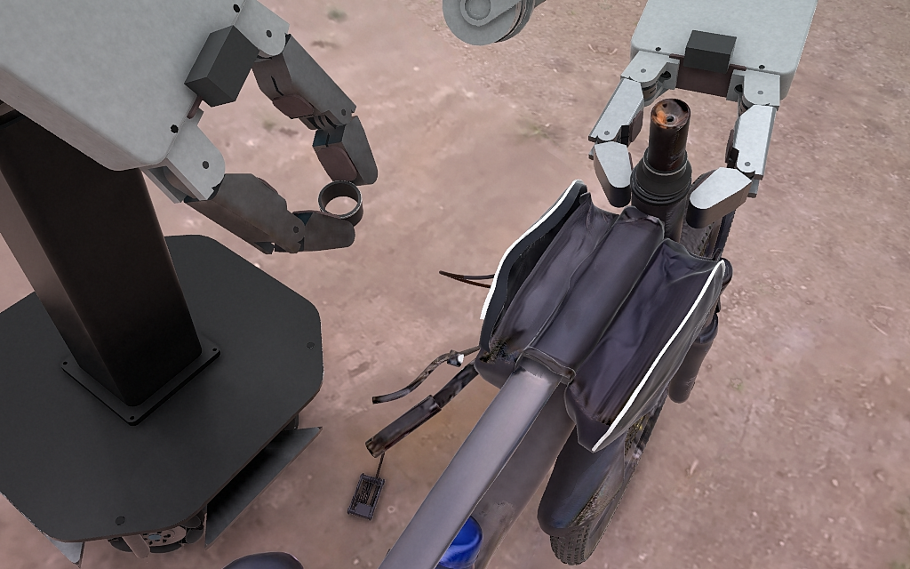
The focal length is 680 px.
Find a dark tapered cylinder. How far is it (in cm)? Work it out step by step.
Location: (675, 182)
Endpoints: (636, 170), (692, 172)
Span in pixels = √((692 - 636)² + (172 - 170)²) = 56 px
True span ≈ 4.5 cm
Distance from the camera = focal length · true span / span in pixels = 680 · 4.5 / 56 = 54.6 cm
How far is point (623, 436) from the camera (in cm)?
75.7
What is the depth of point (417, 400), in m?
1.397
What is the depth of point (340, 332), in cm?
149.2
